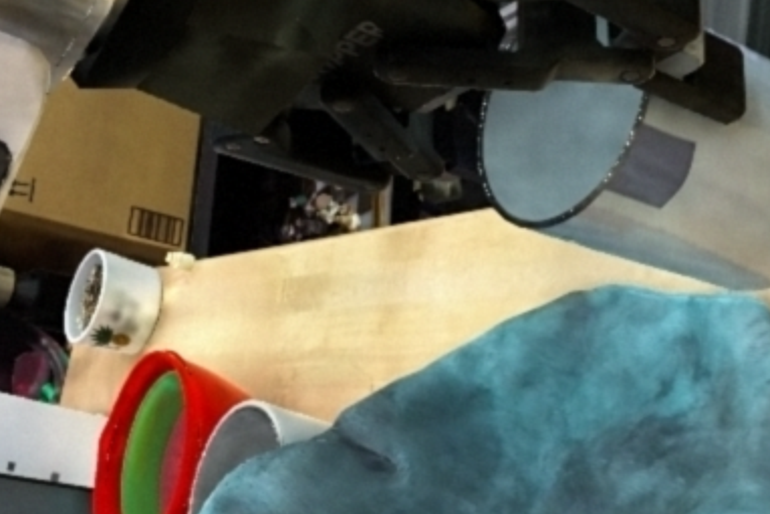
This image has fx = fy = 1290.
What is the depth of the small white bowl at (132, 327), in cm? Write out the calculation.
Real size ~ 7.7 cm
Edge pixels: (103, 348), (125, 258)
Size in the image = sqrt((125 - 103)**2 + (348 - 258)**2) = 93 px
Depth = focal length * real size / size in the image = 1290 * 7.7 / 93 = 106.8 cm
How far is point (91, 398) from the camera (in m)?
1.158
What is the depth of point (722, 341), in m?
0.539
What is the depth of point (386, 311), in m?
0.794
